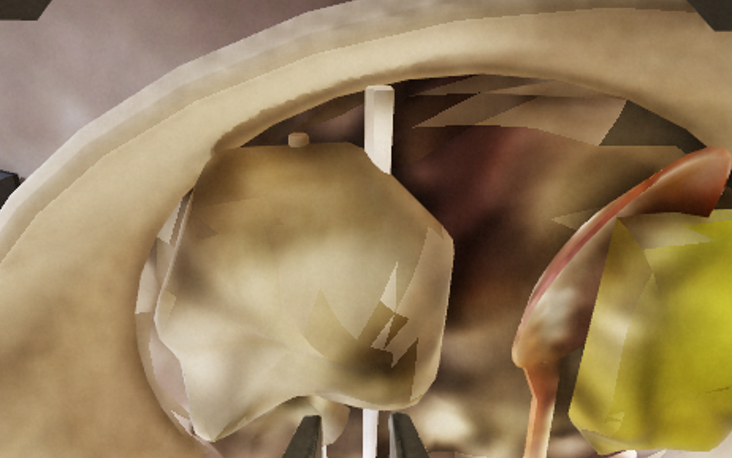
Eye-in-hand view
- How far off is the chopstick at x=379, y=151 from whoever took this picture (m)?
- 0.072 meters
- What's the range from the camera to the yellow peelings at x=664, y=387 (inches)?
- 3.5 inches
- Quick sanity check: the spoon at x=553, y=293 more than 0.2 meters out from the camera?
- no
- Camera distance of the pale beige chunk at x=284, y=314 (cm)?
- 5.7 centimeters
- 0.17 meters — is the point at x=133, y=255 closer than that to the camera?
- yes
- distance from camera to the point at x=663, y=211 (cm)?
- 7.2 centimeters
